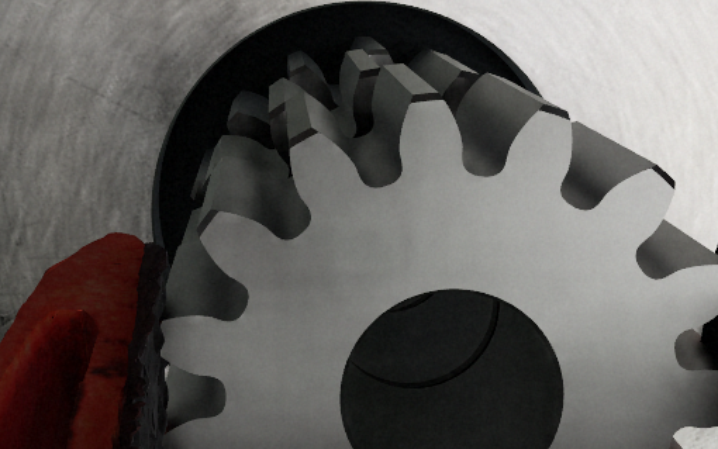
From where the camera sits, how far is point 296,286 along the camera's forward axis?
9.4cm

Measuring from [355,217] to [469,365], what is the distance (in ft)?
0.12

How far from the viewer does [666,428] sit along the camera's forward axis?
9.8 cm

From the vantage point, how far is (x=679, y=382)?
0.318 feet

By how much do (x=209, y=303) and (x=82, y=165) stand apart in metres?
0.07

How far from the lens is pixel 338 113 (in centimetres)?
14.1

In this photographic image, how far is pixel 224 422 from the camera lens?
0.10 meters

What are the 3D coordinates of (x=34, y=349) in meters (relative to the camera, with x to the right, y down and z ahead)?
(-0.021, 0.008, 0.088)

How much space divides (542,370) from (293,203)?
22mm

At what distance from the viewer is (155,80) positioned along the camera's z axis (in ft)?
0.53

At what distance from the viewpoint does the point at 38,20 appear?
0.525ft

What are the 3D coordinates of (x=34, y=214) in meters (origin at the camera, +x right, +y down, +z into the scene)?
(-0.039, -0.001, 0.164)

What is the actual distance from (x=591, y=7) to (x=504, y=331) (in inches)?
2.34

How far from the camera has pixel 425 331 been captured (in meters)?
0.14

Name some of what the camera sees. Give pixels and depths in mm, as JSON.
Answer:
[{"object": "silver gear", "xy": [570, 334], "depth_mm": 96}]
